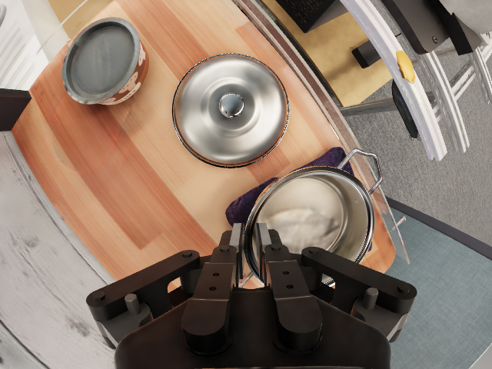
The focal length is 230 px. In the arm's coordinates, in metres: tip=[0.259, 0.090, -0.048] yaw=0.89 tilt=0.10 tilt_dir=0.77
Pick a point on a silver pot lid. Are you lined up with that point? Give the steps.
Silver pot lid: pixel (231, 118)
Spot straight below the gripper: (246, 225)
Offset right in the picture: about -0.009 m
Offset up in the picture: about 0.081 m
Picture right, in the arm's axes = (cos(yaw), sin(yaw)) = (cos(0.89), sin(0.89)) = (0.629, 0.777)
Picture up, in the arm's axes = (-sin(yaw), cos(yaw)) = (-0.777, 0.629)
Move = offset right * picture right + offset up * picture up = -0.009 * (0.629, 0.777) + 0.081 * (-0.777, 0.629) = (-0.069, 0.044) m
New position = tip + move = (0.259, 0.090) + (-0.069, 0.044) = (0.190, 0.134) m
Length of the move = sqrt((-0.069)^2 + 0.044^2) = 0.082 m
Lined up (within 0.02 m)? 0.082 >= 0.02, so no
